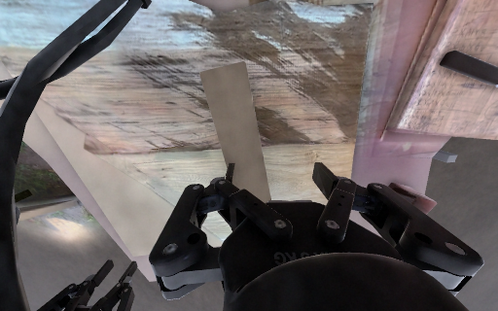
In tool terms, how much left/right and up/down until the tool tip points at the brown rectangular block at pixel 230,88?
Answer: 4.8 centimetres left; 8.2 centimetres up
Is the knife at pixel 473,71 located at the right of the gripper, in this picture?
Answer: yes
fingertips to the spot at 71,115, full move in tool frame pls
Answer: 30.8 centimetres left; 4.7 centimetres up; 8.6 centimetres forward
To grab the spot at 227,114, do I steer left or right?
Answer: left
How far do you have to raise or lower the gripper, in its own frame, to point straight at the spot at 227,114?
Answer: 5.6 centimetres up
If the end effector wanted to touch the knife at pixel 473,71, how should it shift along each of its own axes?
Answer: 27.8 centimetres right; 10.6 centimetres up; 7.5 centimetres forward
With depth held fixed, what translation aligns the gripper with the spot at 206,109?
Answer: 9.3 centimetres left; 5.6 centimetres up
